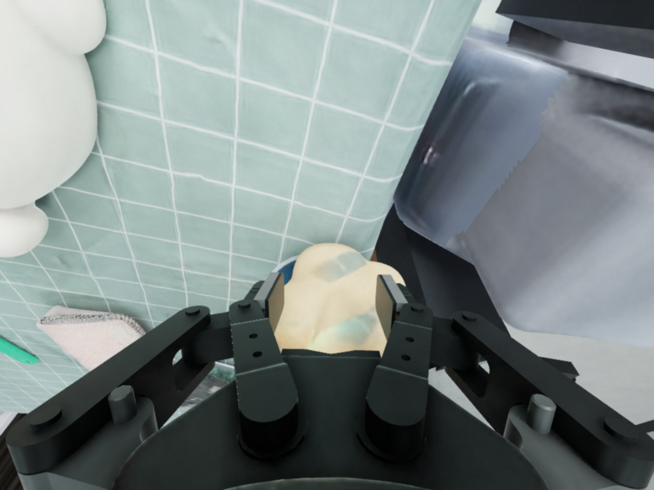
Input: Depth to the spot at pixel (440,381), please. (Unit: cm) Digits only.
Output: 39.0
Input: Depth to the spot at pixel (628,250), please. (Unit: cm) Digits only.
Output: 22.0
Input: Depth to the spot at pixel (444,379), please. (Unit: cm) Digits only.
Output: 38.8
Input: Depth to the spot at pixel (490,200), please. (Unit: cm) Digits only.
Output: 36.4
Input: Depth to the spot at pixel (628,1), please. (Unit: cm) Digits only.
Output: 23.6
Input: Depth to the spot at pixel (324,273), please. (Unit: cm) Digits only.
Output: 21.5
